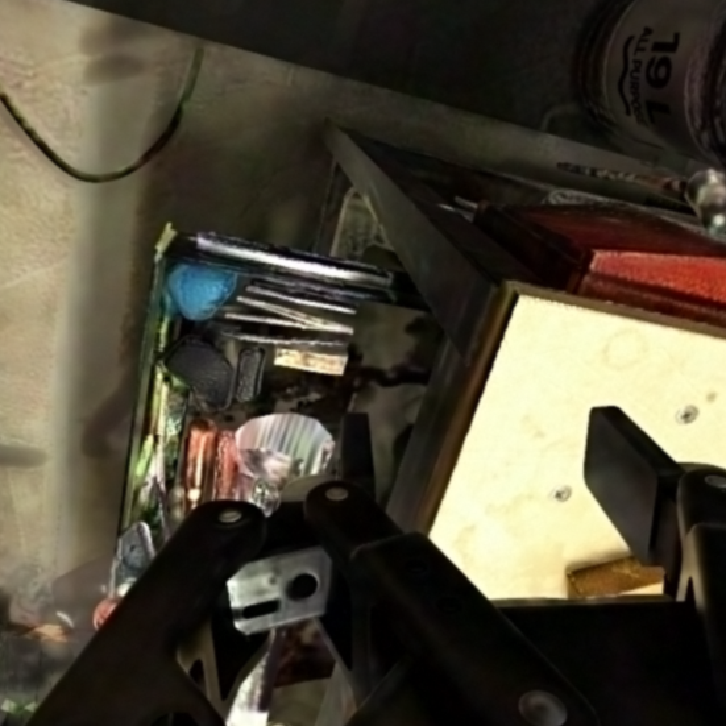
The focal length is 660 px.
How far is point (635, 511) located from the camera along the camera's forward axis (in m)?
0.14

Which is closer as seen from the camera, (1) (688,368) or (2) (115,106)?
(1) (688,368)

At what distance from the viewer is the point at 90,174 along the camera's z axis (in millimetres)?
1041

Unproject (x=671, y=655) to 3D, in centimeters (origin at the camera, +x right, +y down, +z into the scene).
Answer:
(3.9, 3.7, 8.3)

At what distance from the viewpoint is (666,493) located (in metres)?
0.13

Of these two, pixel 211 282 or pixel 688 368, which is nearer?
pixel 688 368

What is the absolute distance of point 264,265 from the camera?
39.3cm

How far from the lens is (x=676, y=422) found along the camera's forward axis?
26.0cm

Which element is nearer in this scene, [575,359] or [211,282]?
[575,359]

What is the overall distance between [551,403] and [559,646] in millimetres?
171

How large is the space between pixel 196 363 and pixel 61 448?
98.3cm

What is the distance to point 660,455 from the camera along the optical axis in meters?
0.13

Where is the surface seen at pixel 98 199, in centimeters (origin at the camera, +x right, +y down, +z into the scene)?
(-43.0, -26.5, 106.9)

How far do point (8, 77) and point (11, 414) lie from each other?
580 mm

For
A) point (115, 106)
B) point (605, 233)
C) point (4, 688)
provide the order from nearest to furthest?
point (605, 233), point (115, 106), point (4, 688)

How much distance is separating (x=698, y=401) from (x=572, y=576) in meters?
0.09

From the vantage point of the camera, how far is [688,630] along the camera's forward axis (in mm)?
88

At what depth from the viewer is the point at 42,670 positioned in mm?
1480

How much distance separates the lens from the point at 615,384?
0.25m

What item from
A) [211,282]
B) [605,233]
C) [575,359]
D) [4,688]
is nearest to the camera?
[575,359]

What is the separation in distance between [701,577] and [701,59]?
84.3cm

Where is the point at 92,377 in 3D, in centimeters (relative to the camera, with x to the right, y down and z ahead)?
(-49.3, 2.7, 119.7)

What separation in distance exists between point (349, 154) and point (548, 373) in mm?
518
